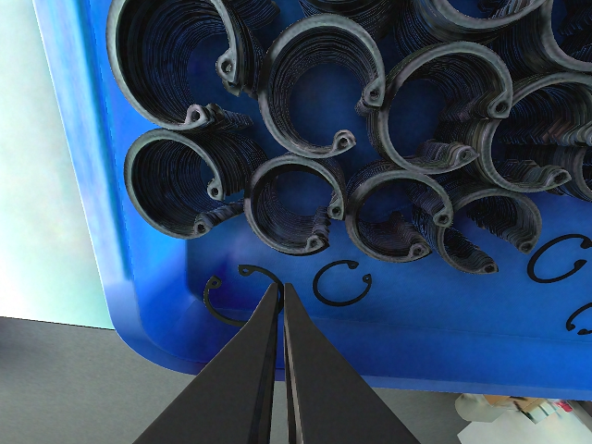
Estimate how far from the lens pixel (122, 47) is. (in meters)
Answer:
Somewhere near 0.064 m.
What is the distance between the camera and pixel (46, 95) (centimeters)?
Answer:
9.7 cm from the camera.
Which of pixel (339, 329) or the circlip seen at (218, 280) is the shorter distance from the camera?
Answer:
The circlip seen at (218, 280) sits closer.
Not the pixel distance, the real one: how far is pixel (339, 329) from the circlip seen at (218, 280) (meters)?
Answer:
About 0.095 m apart.
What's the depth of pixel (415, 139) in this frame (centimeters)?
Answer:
About 10.9 cm from the camera.
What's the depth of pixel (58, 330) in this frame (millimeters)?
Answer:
1168 mm.
